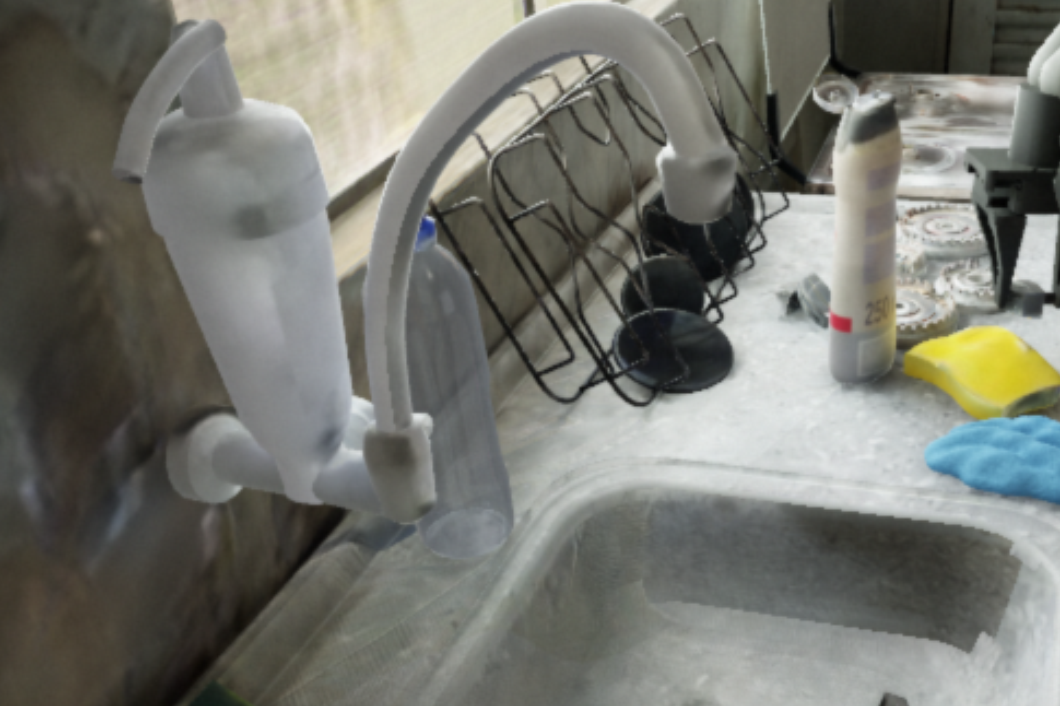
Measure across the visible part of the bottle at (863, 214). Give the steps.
Real span ≈ 21.1 cm
Edges: (856, 85), (872, 379)
Span in the image = √((872 - 856)² + (379 - 85)²) = 294 px
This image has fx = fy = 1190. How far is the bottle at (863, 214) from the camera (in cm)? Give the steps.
Depth = focal length × real span / span in the image = 1190 × 21.1 / 294 = 85.4 cm
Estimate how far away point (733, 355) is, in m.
0.932
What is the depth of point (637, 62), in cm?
38.9
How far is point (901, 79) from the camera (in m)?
1.852
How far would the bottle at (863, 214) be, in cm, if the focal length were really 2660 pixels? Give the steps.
Depth = focal length × real span / span in the image = 2660 × 21.1 / 294 = 190.9 cm
